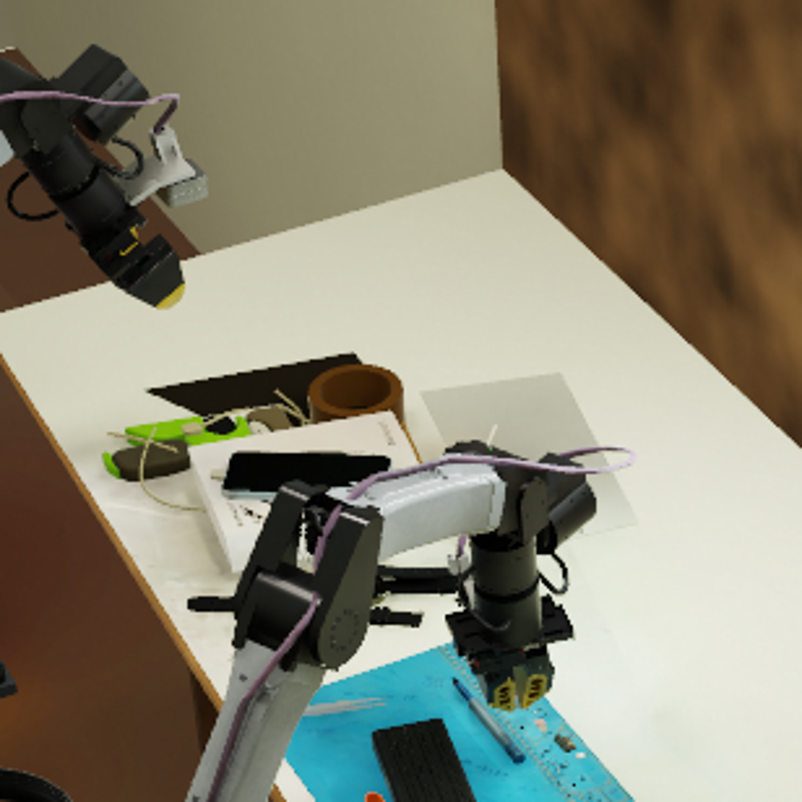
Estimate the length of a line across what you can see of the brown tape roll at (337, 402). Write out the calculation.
True size: about 10.2 cm
Opposite edges: (307, 392), (403, 397)
Size in the image = sqrt((403 - 307)^2 + (397 - 392)^2) = 96 px
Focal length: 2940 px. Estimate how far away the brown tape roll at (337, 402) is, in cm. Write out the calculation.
Depth = focal length * true size / size in the image = 2940 * 10.2 / 96 = 312.4 cm
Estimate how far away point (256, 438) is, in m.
3.019
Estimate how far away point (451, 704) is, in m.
2.732
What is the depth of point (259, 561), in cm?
232.7
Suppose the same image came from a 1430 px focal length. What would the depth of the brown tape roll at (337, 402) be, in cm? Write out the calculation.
Depth = focal length * true size / size in the image = 1430 * 10.2 / 96 = 151.9 cm
